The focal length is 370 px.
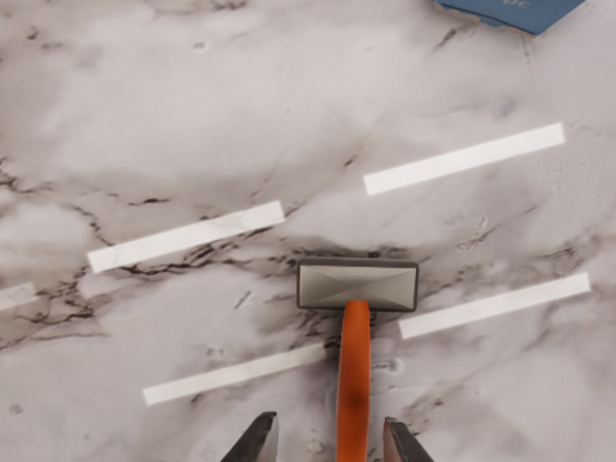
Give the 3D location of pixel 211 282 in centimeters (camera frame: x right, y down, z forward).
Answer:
(-3.4, 1.9, 13.9)

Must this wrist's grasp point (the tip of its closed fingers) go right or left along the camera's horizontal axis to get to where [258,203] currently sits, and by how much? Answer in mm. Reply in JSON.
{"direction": "left", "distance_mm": 25}

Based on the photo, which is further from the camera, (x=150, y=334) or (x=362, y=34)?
(x=150, y=334)

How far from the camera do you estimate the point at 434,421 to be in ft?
0.455

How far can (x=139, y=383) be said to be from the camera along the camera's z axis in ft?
0.480

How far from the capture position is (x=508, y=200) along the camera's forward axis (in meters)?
0.126

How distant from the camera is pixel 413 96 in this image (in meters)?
0.124

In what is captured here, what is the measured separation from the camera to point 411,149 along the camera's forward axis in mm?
126

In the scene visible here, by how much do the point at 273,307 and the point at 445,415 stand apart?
0.254 feet

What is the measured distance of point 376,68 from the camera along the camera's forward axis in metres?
0.124

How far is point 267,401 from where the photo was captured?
0.143 metres

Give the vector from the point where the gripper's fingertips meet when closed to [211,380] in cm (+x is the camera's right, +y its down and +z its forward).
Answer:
(-4.4, 0.5, 3.5)

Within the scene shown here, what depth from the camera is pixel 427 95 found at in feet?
0.405

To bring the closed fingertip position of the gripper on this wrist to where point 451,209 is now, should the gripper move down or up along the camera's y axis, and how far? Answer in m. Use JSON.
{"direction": "up", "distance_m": 0.058}

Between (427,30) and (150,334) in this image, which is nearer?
(427,30)

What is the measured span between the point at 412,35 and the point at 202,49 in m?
0.070

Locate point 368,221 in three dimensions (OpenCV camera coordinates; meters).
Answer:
(0.022, -0.003, 0.131)

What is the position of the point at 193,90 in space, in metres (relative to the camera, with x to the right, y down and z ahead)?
(-0.038, -0.048, 0.130)

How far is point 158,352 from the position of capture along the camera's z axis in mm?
144

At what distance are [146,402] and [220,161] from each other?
9.5 cm

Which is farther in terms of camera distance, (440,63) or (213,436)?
(213,436)

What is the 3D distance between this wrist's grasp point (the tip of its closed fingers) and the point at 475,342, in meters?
0.060

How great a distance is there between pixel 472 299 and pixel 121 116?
0.139m

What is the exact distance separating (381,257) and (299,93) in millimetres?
64

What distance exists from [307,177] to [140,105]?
0.202 feet
